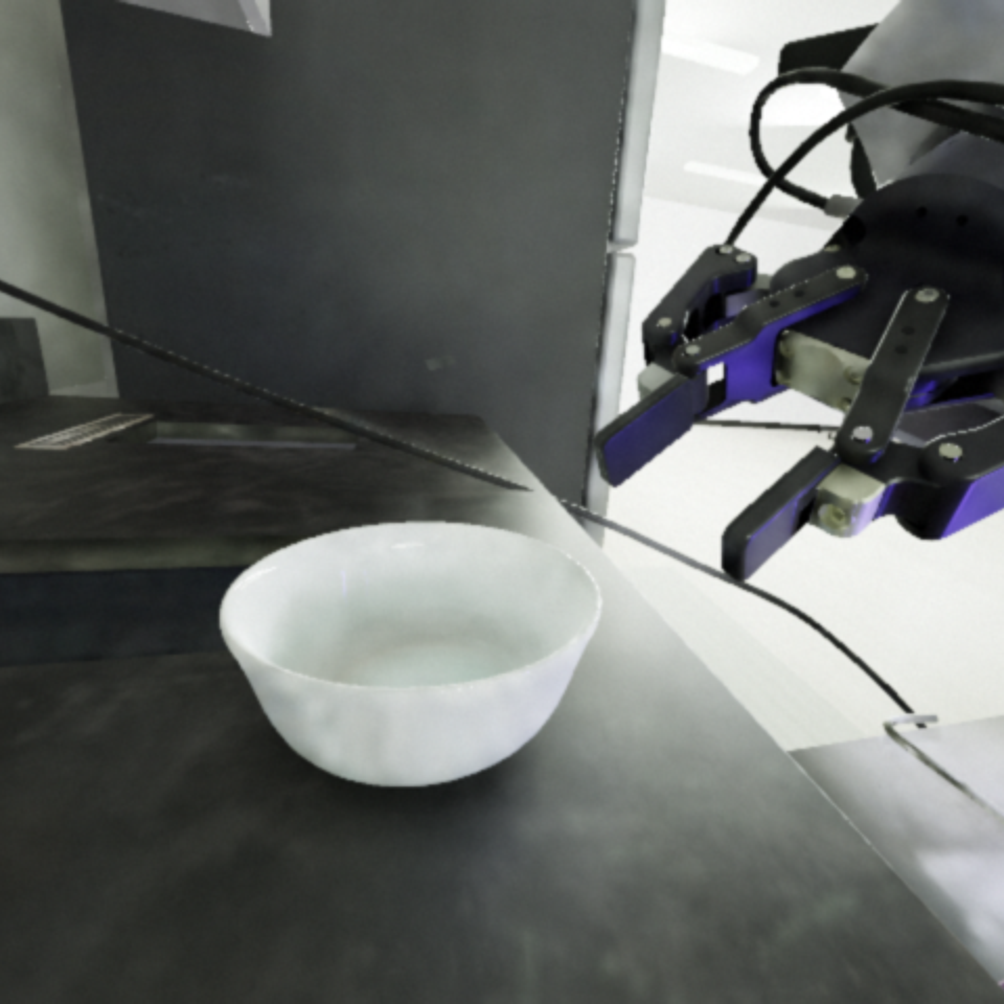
[request] Quick check: the white bowl wider than 5 centimetres?
[a] No
[b] Yes
[reply] b
[request] The white bowl — depth?
[a] 40.0 centimetres
[b] 28.1 centimetres
[c] 19.8 centimetres
[reply] c
